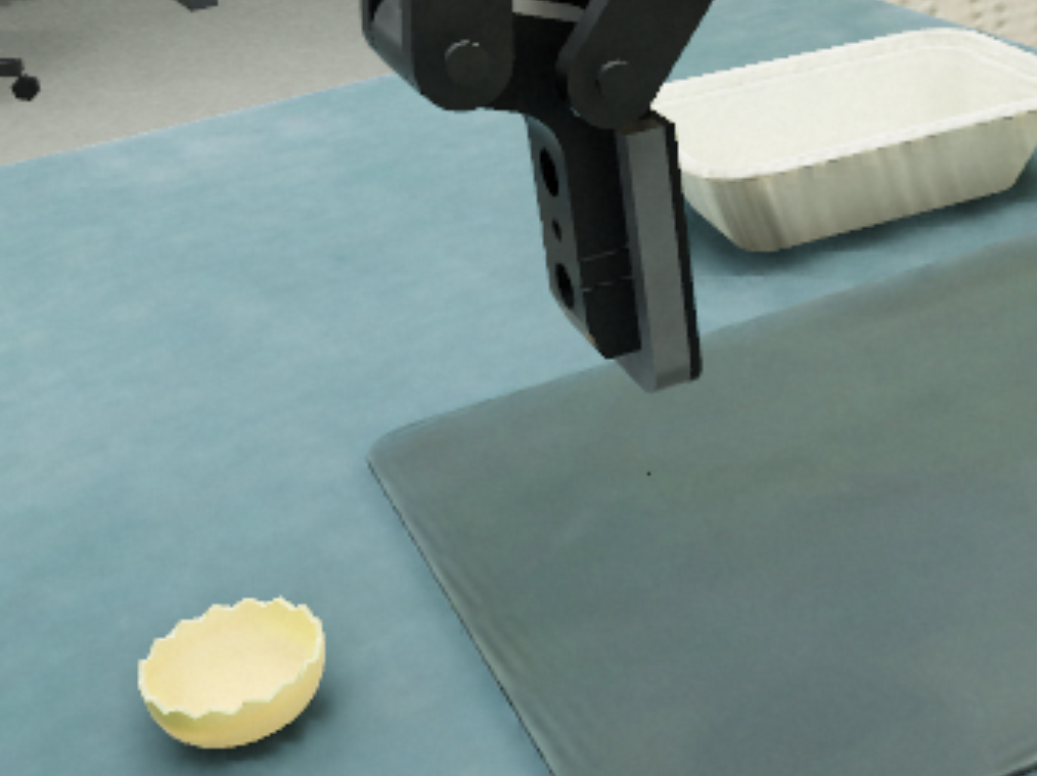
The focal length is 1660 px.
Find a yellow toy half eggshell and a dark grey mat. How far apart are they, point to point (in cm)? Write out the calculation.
Yellow toy half eggshell: at (194, 685), depth ~ 44.1 cm
Dark grey mat: at (744, 657), depth ~ 43.0 cm
Gap across the image ~ 14.6 cm
Depth gap = 44.1 - 43.0 = 1.1 cm
Distance = sqrt(gap across the image**2 + depth gap**2) = sqrt(14.6**2 + 1.1**2) = 14.6 cm
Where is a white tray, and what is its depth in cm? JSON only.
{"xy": [780, 124], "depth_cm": 75.2}
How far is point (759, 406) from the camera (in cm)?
55.3
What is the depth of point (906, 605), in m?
0.444
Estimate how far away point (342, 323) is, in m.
0.653
